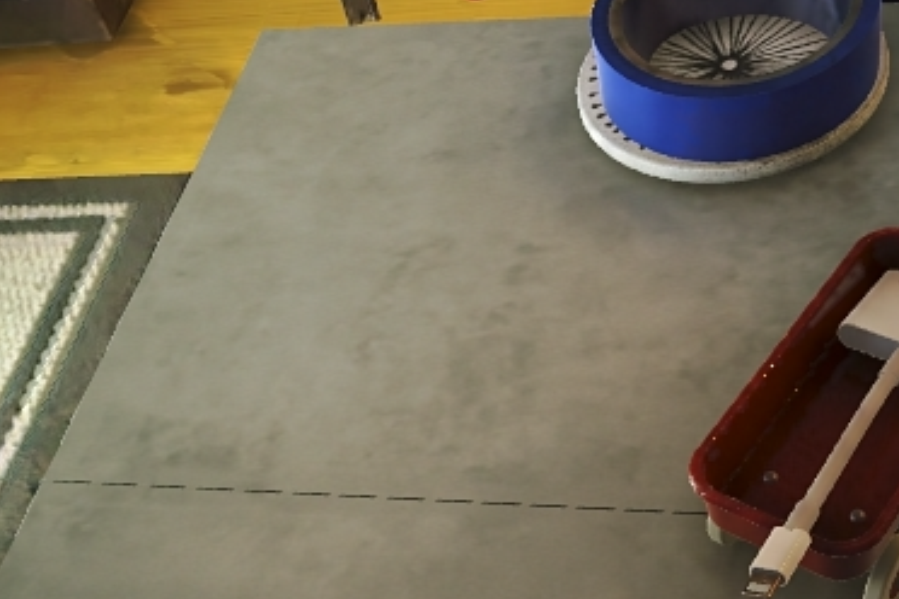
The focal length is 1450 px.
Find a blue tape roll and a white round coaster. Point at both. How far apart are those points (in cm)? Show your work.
Blue tape roll: at (818, 92), depth: about 44.1 cm
White round coaster: at (615, 146), depth: about 47.4 cm
Offset in the image plane: about 6.0 cm
Depth offset = 47.4 - 44.1 = 3.3 cm
Total distance = sqrt(offset in the image plane^2 + depth offset^2) = sqrt(6.0^2 + 3.3^2) = 6.8 cm
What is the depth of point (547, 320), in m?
0.44
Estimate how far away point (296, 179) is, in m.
0.51
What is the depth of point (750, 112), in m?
0.44
